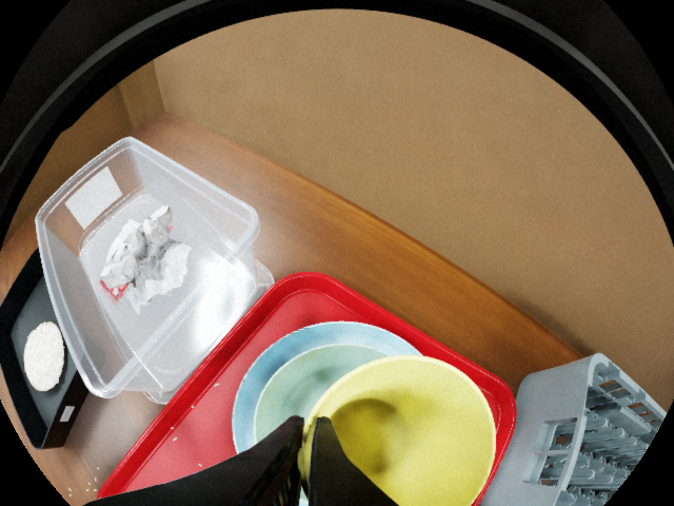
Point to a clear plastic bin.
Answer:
(194,313)

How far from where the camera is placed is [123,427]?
15.1 centimetres

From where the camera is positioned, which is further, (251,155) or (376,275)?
(251,155)

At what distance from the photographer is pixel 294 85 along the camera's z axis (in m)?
0.266

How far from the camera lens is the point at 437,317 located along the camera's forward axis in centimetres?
26.1

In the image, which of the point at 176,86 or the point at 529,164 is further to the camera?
the point at 176,86

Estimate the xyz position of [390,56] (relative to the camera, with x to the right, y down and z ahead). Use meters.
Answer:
(0.049, -0.183, 0.183)

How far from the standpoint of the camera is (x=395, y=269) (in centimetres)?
29.3

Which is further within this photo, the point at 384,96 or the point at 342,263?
the point at 342,263

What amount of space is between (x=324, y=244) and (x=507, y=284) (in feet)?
0.779

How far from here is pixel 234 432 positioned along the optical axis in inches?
6.14

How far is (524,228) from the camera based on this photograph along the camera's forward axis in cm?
21.1

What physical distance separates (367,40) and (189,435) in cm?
40.8

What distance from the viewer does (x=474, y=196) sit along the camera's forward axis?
23.1 cm

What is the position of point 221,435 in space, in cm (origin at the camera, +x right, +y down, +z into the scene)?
(-10.4, 16.4, 17.0)

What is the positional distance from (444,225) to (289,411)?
253mm

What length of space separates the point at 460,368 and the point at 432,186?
7.66 inches

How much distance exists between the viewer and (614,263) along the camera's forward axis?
0.149 metres

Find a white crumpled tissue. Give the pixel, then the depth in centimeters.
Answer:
[132,260], 20.5 centimeters
